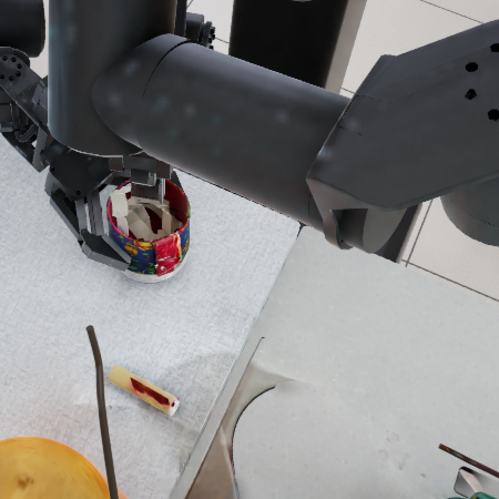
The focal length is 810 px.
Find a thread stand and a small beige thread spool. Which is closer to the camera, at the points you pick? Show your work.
Thread stand: pixel (114, 494), depth ≈ 24.3 cm
Small beige thread spool: pixel (172, 401), depth ≈ 76.0 cm
Compare the depths: 24.3 < 76.0
Closer to the camera: thread stand
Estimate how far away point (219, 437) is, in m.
0.783
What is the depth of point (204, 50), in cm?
48.0
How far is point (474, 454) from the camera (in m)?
0.795
